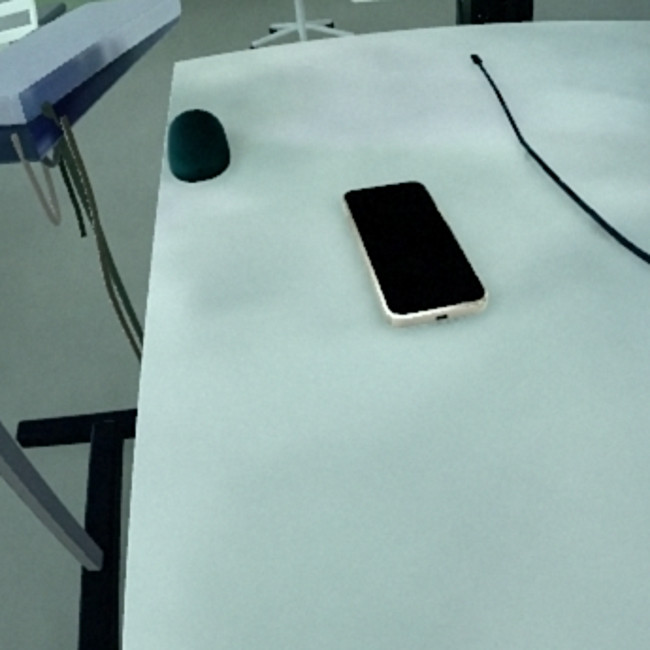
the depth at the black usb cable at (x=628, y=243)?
15.9 in
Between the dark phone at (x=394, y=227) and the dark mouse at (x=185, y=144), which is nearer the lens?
The dark phone
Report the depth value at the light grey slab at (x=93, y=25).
17.4 in
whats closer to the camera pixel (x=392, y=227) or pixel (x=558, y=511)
Pixel (x=558, y=511)
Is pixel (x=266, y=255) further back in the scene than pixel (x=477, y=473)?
Yes
